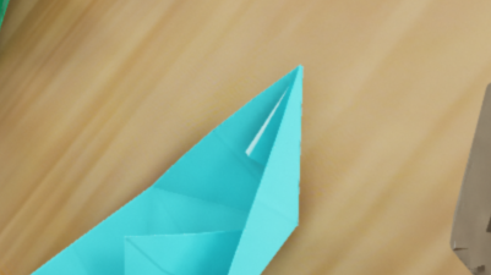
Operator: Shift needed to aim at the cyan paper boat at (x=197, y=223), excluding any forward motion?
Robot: Right 2.3 centimetres and down 12.1 centimetres.
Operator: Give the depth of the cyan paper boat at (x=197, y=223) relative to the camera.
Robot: 29.7 centimetres.
